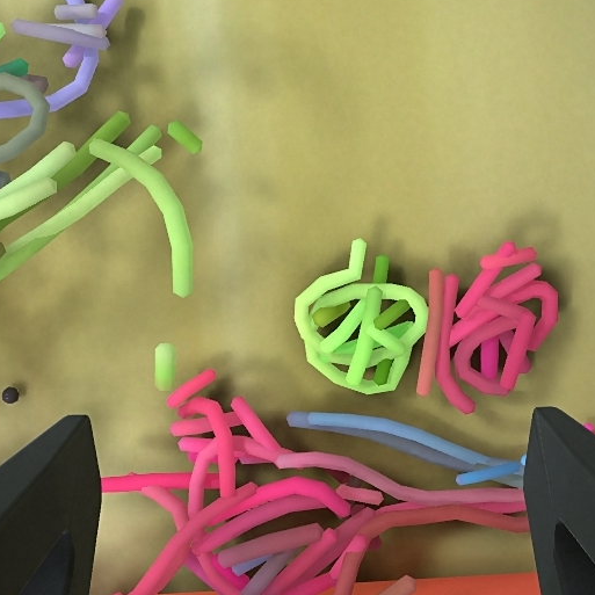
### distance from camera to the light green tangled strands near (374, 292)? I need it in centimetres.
approximately 27.2 centimeters

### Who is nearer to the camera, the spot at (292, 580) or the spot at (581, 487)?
the spot at (581, 487)

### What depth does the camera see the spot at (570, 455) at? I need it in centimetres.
approximately 9.9 centimeters

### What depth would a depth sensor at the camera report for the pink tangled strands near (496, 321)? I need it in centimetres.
approximately 27.6 centimeters

